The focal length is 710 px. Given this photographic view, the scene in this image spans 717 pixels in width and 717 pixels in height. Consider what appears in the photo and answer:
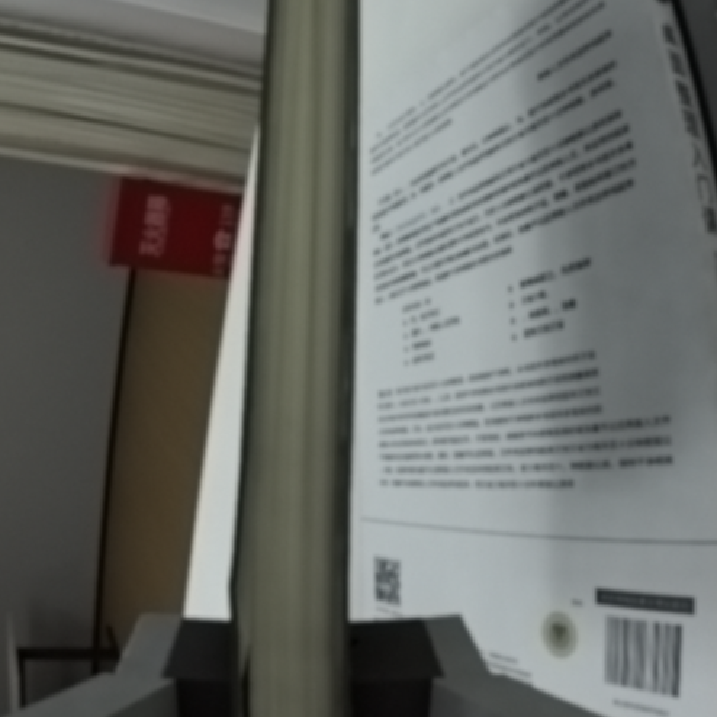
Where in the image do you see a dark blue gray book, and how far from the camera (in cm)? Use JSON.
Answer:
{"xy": [320, 269], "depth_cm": 7.2}

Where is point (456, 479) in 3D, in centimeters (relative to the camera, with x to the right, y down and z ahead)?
(3.7, 4.6, 26.4)

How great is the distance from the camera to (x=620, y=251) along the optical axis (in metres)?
0.199

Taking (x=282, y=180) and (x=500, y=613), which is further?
(x=500, y=613)

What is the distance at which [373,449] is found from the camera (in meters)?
0.316

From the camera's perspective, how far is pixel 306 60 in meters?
0.075

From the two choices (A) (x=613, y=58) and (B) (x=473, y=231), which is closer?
(A) (x=613, y=58)

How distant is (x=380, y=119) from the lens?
0.321 metres

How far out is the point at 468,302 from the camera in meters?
0.262

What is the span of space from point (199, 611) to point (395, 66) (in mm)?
547

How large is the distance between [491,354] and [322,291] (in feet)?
0.607

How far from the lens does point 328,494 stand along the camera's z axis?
0.229 feet

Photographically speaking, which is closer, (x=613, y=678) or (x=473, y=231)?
(x=613, y=678)

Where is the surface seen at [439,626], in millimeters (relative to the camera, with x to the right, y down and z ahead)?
(10, 32, 81)

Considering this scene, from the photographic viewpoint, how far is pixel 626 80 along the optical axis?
195mm

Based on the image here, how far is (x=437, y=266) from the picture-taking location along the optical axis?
0.280 metres

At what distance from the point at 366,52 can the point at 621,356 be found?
0.337 metres

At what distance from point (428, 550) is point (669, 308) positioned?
0.140 m
